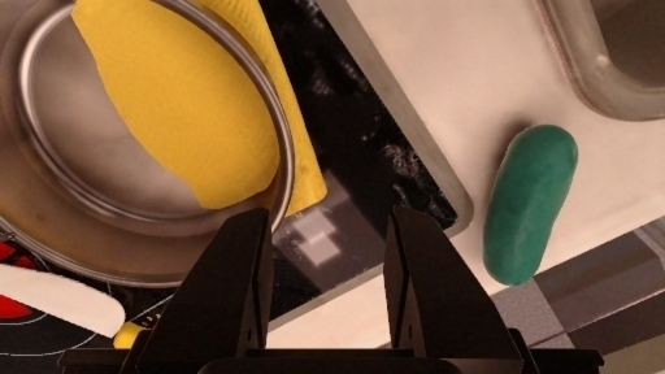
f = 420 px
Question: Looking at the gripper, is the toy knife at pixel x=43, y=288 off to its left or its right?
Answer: left

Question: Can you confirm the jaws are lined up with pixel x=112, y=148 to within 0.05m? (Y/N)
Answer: N

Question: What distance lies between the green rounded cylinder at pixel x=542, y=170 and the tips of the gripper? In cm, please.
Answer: 7.8cm

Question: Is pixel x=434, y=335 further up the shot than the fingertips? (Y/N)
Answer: N

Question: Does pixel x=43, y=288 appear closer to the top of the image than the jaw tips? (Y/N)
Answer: N

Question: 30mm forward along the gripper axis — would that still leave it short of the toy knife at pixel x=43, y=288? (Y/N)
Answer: Y

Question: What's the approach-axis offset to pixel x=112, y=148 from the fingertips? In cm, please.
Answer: 4.1cm

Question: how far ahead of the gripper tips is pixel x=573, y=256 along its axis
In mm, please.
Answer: 56mm

